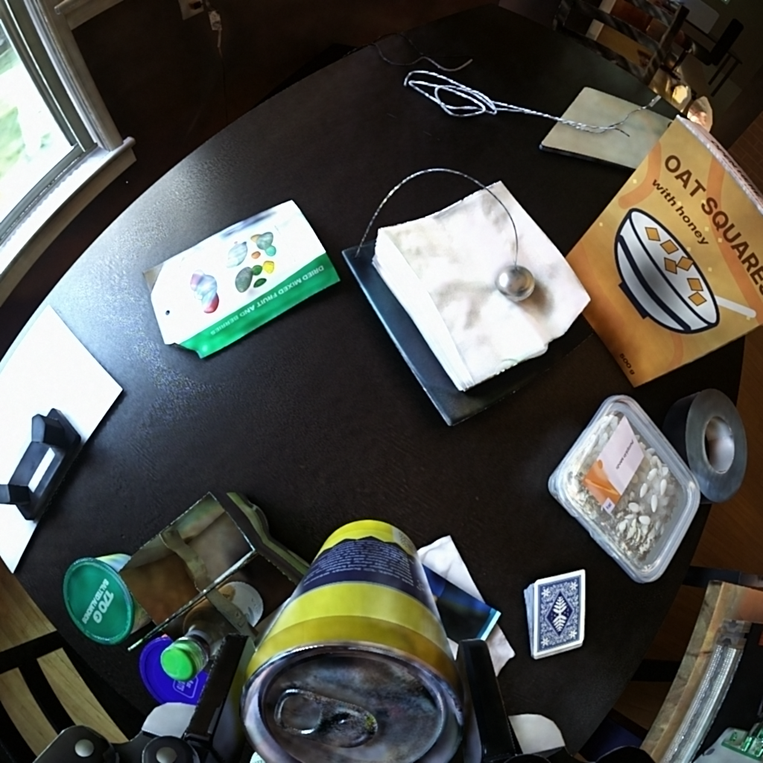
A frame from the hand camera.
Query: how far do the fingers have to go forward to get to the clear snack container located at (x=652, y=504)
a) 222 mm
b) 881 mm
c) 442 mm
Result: a)
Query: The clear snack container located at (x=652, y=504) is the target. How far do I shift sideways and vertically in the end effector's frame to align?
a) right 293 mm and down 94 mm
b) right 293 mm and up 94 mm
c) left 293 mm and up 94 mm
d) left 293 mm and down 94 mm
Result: a)
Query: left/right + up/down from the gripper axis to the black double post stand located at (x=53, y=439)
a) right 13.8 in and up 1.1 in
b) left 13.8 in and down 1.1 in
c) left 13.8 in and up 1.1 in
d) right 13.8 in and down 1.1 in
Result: b)
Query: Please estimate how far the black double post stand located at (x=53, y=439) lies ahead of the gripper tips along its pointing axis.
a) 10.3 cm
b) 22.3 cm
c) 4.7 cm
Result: b)
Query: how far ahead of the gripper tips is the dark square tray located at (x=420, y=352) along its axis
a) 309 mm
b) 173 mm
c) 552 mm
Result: a)
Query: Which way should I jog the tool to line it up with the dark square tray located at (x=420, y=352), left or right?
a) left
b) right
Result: b)
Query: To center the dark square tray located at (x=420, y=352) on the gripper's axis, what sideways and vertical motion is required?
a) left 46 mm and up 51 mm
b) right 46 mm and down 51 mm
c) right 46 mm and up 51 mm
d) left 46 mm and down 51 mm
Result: c)
